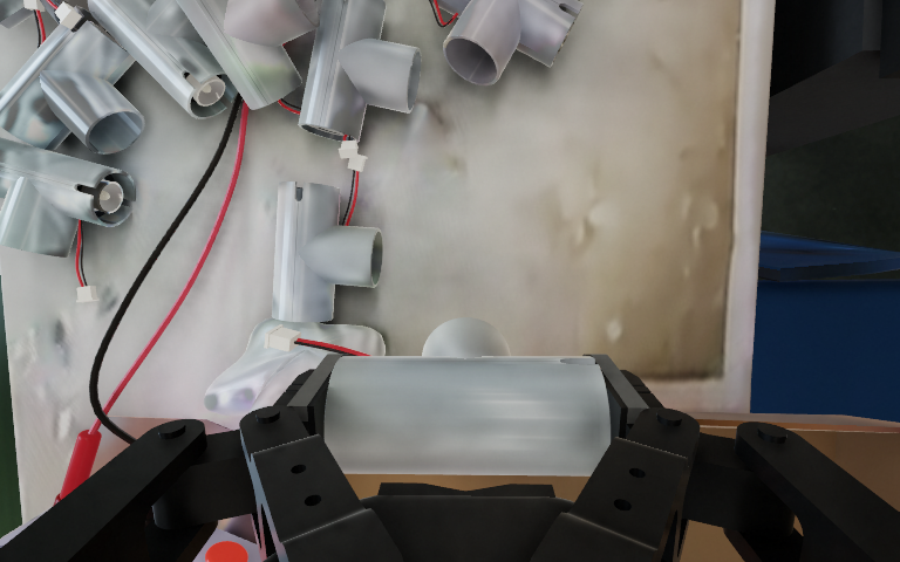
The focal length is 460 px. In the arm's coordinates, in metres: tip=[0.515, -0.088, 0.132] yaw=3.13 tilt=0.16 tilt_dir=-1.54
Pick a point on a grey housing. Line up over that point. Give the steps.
Grey housing: at (359, 61)
Where the gripper would land: (466, 321)
Gap right in the image ≈ -0.054 m
Gap up in the image ≈ 0.136 m
Image right, in the arm's axes = (cos(yaw), sin(yaw)) = (cos(3.13), sin(3.13)) = (-1.000, 0.012)
Image up, in the arm's axes = (-sin(yaw), cos(yaw)) = (-0.012, -1.000)
Move = gap right × image right + gap up × image up = -0.054 × (-1.000, 0.012) + 0.136 × (-0.012, -1.000) = (0.052, -0.137) m
Target = tip + move = (0.515, -0.088) + (0.052, -0.137) = (0.567, -0.225) m
Length of the move = √(0.052² + (-0.137)²) = 0.147 m
Lined up to begin with (within 0.02 m)? 0.147 ≥ 0.02, so no
